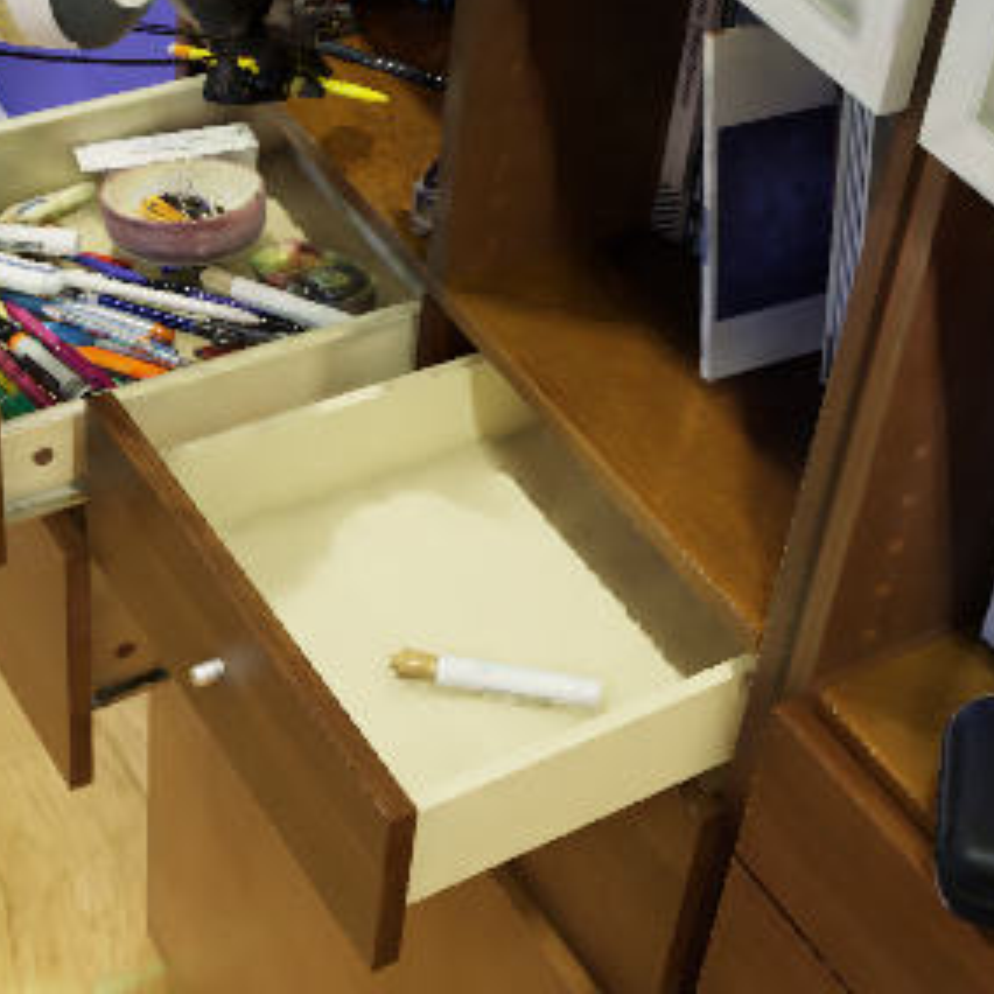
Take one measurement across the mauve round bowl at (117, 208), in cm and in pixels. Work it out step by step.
Actual size ≈ 10.7 cm
Edge pixels: (102, 211), (265, 211)
Size in pixels = 265 − 102 = 163 px
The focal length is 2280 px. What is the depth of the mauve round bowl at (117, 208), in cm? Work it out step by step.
Distance from the camera = focal length × actual size ÷ size in pixels = 2280 × 10.7 ÷ 163 = 149.7 cm
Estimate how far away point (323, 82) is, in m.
1.463
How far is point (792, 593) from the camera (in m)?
1.178
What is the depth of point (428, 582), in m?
1.383
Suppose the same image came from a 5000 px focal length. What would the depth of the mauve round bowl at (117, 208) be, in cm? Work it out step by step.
Distance from the camera = focal length × actual size ÷ size in pixels = 5000 × 10.7 ÷ 163 = 328.2 cm
